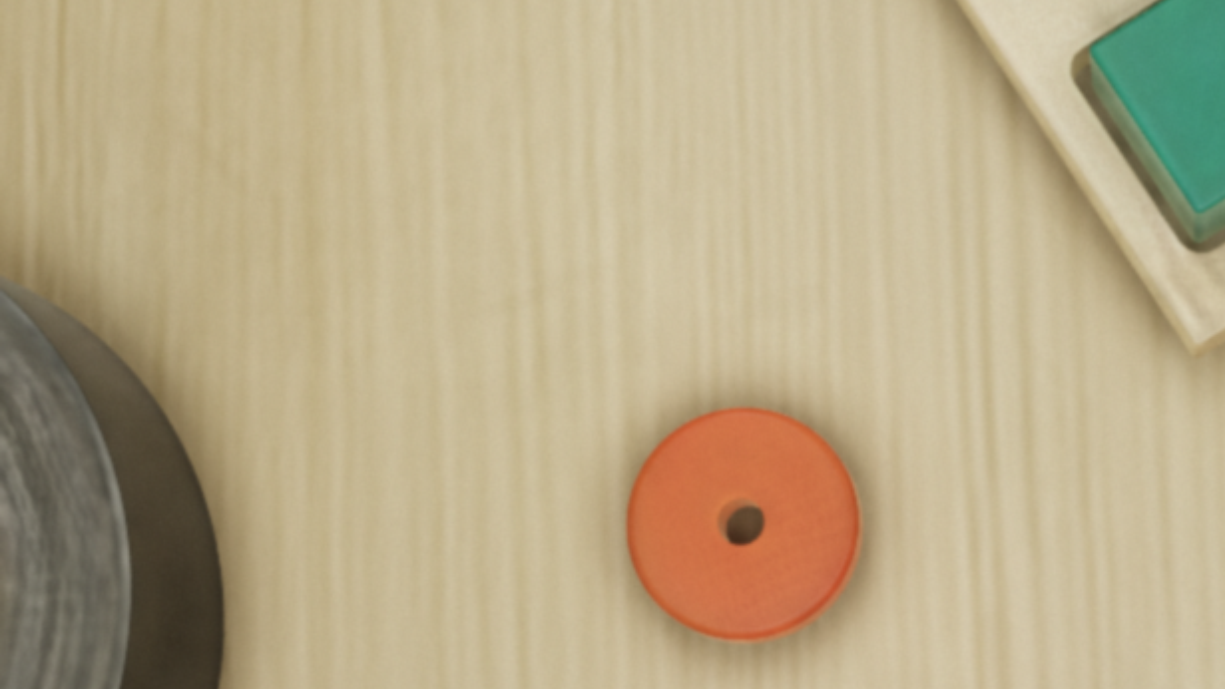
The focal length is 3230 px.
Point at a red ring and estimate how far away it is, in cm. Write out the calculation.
Location: (702, 488)
Edges: (625, 525), (862, 525)
Span in the image = 862 - 625 = 237 px
Real span ~ 3.8 cm
Depth = focal length * real span / span in the image = 3230 * 3.8 / 237 = 51.8 cm
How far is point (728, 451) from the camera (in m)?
0.515
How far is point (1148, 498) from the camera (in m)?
0.521
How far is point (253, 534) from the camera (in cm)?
52.7
